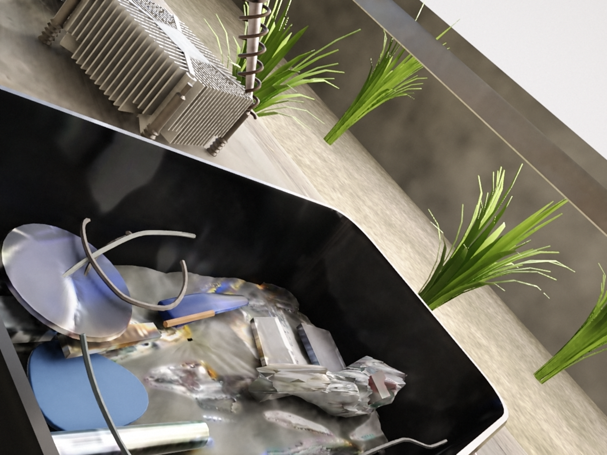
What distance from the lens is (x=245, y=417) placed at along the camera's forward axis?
172 mm

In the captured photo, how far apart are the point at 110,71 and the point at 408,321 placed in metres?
0.183

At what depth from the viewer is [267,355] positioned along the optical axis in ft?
0.663

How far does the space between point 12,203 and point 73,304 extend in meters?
0.030

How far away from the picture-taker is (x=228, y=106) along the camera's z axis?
0.318 metres

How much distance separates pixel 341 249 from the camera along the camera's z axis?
26.1cm

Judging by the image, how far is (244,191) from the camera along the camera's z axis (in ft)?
0.657

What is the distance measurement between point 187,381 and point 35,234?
2.26 inches

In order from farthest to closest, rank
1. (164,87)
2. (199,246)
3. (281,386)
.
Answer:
(164,87), (199,246), (281,386)

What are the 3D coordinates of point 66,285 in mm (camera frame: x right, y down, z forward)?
(-56, 14, 140)

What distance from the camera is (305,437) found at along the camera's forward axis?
18.6 centimetres

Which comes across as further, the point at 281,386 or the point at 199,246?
the point at 199,246

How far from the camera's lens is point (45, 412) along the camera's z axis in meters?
0.121

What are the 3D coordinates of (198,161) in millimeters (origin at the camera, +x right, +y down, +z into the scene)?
(-31, -20, 176)

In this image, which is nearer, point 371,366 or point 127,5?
point 371,366

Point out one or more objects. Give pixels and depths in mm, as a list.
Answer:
- silver heat sink (186, 82): 273 mm
- crumpled silvery wrapper (361, 395): 204 mm

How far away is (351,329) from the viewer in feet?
0.829

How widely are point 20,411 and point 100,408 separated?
0.027 metres
